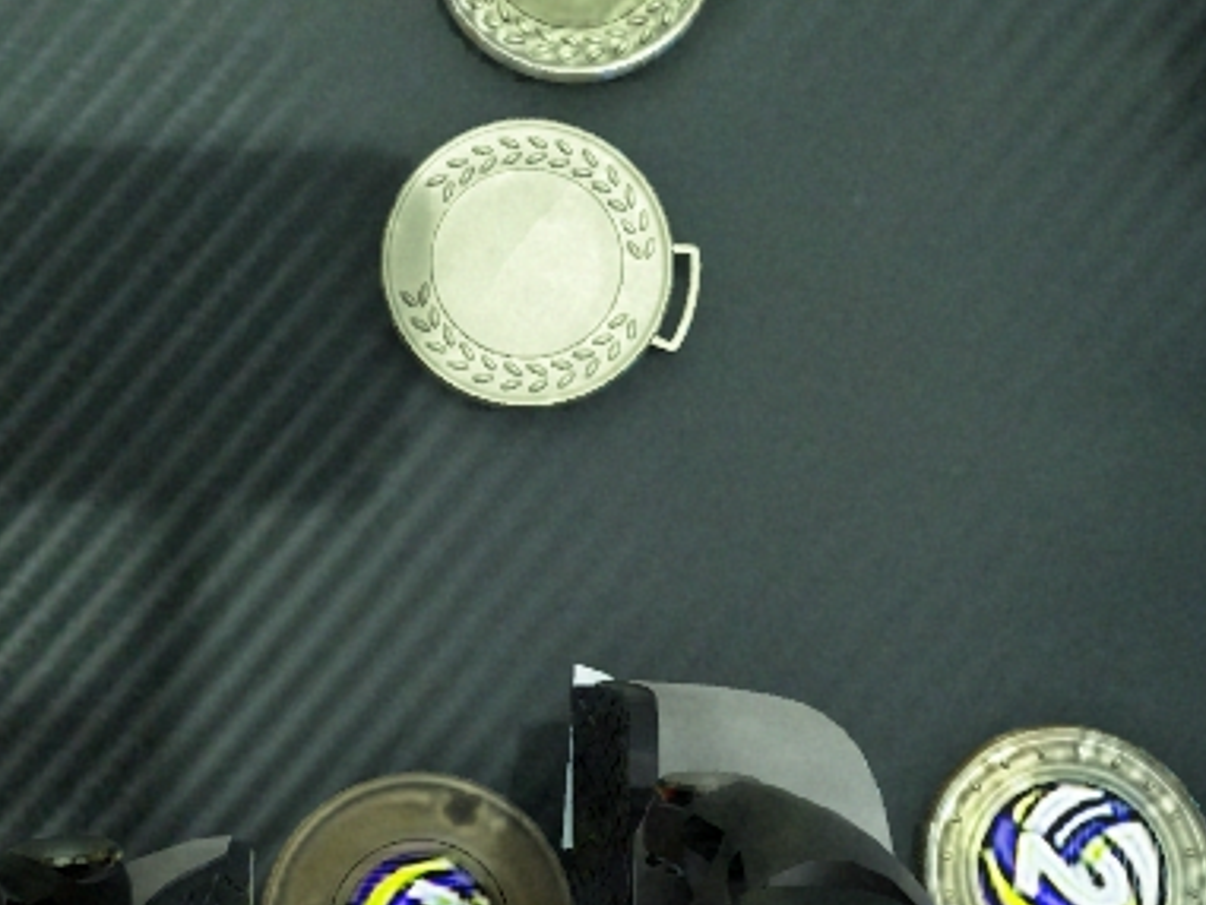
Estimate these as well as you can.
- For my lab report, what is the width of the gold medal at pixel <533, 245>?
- approximately 3.7 cm
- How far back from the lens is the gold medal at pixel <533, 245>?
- approximately 13.1 cm
